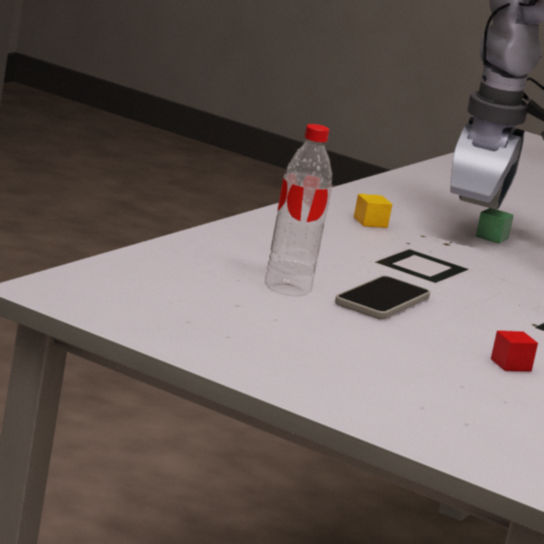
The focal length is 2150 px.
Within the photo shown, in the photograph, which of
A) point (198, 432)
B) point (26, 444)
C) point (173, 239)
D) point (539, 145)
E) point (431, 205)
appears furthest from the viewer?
point (198, 432)

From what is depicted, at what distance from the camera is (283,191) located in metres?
2.798

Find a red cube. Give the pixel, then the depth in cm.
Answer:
(504, 354), 269.6 cm

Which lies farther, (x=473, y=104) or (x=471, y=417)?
(x=473, y=104)

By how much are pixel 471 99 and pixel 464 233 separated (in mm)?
220

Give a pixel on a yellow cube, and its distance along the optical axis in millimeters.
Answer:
(371, 204), 3188 millimeters

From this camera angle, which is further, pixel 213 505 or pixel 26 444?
pixel 213 505

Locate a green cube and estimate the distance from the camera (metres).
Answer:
(491,218), 3.232 metres

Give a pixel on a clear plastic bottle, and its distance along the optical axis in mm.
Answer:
[314, 163], 2774 mm

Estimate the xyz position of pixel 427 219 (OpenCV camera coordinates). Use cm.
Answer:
(23.9, -8.0, 329.8)

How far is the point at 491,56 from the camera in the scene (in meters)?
3.137

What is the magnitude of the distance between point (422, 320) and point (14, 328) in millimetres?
1998

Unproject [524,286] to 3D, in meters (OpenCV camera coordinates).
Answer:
(0.358, 0.020, 3.058)

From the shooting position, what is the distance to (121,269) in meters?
2.814

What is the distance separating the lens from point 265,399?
246.2 cm

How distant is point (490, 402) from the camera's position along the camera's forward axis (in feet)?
8.472

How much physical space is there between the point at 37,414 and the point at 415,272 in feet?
2.026

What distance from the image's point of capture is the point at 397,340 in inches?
107.77

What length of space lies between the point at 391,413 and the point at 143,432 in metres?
1.818

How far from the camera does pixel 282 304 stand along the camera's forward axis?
2791 millimetres

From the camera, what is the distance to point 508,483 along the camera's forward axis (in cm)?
235.1
